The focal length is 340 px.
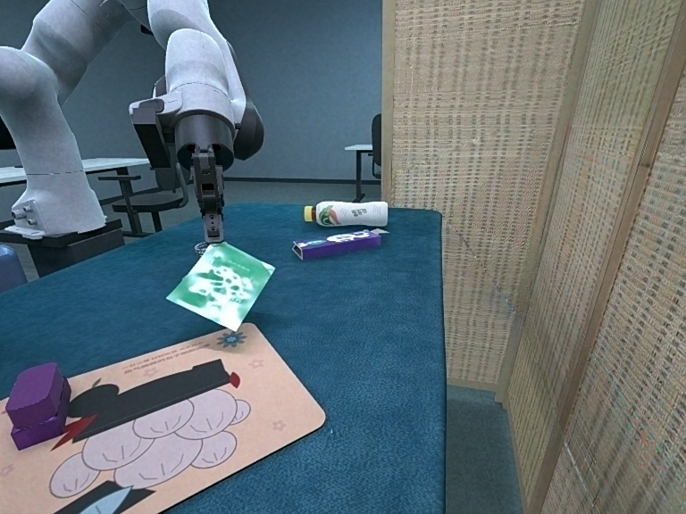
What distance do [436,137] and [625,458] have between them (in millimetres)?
838

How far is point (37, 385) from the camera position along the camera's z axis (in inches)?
11.47

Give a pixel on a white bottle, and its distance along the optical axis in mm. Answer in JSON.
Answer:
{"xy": [372, 218], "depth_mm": 847}

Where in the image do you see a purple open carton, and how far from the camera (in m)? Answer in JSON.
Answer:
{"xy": [316, 248], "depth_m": 0.672}

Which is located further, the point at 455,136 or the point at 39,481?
the point at 455,136

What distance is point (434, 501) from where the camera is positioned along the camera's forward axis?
0.236 meters

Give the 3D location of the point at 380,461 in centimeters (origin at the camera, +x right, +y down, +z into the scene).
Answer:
(2.9, 16.2, 26.5)

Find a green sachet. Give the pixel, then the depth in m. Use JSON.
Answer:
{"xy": [219, 281], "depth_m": 0.402}

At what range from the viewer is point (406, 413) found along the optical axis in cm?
30.9

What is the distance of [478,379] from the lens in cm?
126.3

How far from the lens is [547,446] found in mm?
745

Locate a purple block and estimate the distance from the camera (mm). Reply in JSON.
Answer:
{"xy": [37, 395], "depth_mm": 281}

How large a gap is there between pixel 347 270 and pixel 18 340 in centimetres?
46.8

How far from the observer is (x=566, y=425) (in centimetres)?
64.7

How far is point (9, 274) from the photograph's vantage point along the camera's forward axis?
0.704 meters

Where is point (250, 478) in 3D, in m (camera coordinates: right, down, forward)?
(-0.070, 0.168, 0.254)

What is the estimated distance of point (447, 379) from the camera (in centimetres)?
129.2

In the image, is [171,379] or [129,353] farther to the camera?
[129,353]

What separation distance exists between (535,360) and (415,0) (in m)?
1.028

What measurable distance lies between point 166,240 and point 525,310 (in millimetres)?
1081

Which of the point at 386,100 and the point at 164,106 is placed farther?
the point at 386,100
